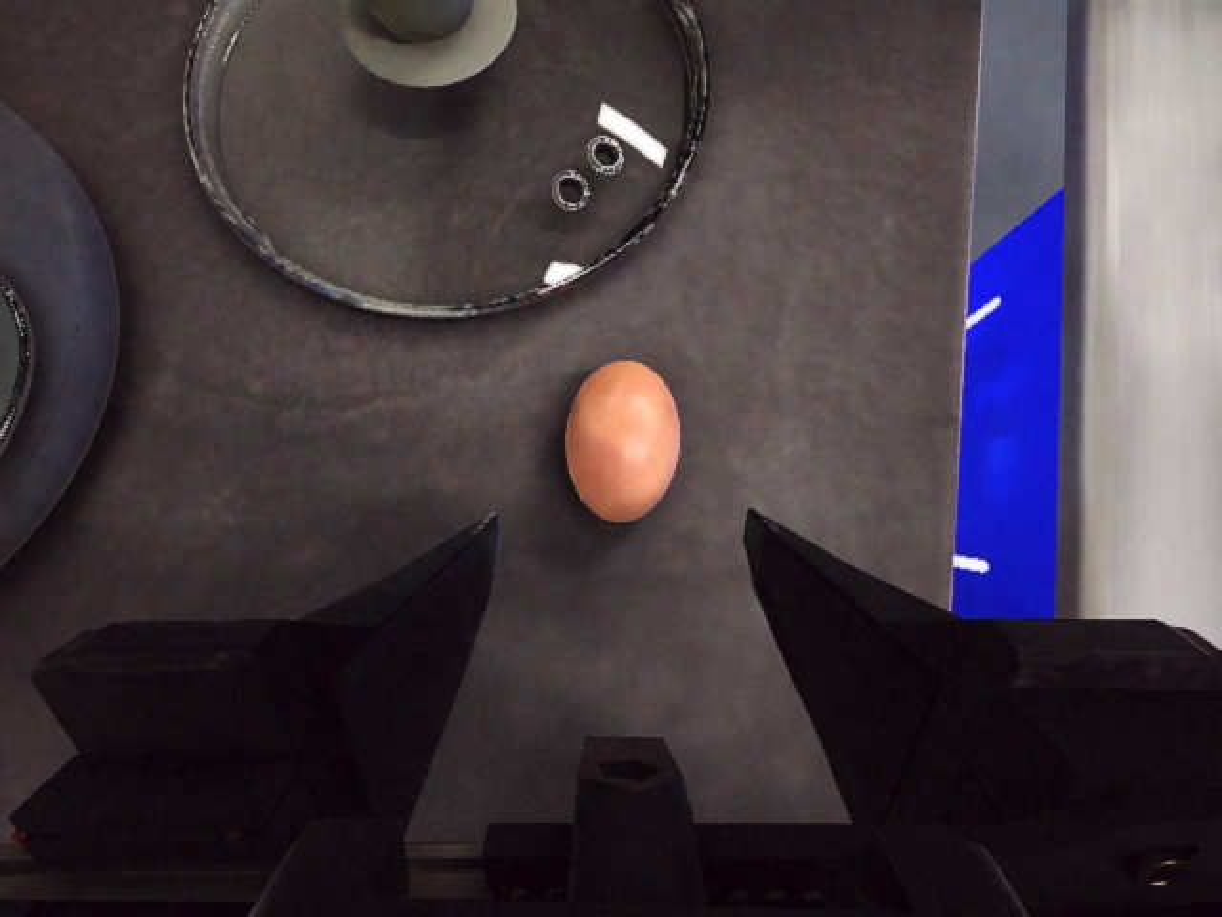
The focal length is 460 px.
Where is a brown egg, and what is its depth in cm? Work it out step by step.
Pixel: (610, 447)
Endpoints: (622, 361), (622, 521)
Apparent span = 521 − 361 = 160 px
Actual span ≈ 5.7 cm
Depth = focal length × actual span / apparent span = 460 × 5.7 / 160 = 16.4 cm
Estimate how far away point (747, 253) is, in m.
0.21
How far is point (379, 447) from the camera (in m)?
0.19
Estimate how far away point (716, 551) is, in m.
0.19
